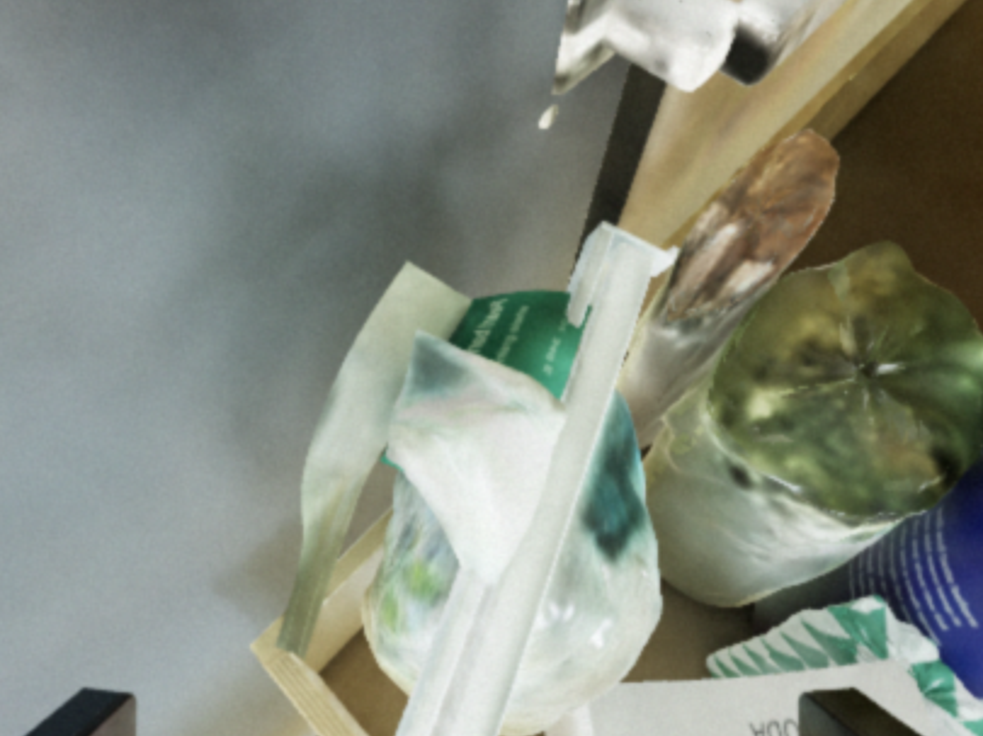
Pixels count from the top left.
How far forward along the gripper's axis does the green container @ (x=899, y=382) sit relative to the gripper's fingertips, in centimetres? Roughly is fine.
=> About 10 cm
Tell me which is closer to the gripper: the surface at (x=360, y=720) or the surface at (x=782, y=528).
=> The surface at (x=782, y=528)
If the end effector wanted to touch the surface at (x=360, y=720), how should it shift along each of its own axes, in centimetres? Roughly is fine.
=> 3 cm left, 8 cm down, 20 cm forward
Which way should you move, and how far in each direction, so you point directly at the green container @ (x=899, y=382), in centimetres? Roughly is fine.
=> 13 cm right, 5 cm up
